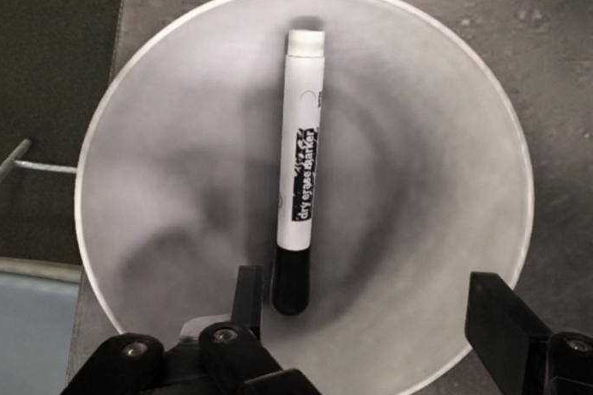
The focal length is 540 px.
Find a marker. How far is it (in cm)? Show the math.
Pixel: (296, 221)
Edges: (290, 249), (307, 29)
Size in pixels = √((307 - 290)² + (249 - 29)²) = 221 px
Physical size ≈ 9.6 cm
Depth = focal length · physical size / size in pixels = 540 · 9.6 / 221 = 23.5 cm
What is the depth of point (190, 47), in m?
0.217
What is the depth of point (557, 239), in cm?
27.3
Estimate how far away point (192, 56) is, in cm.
22.4
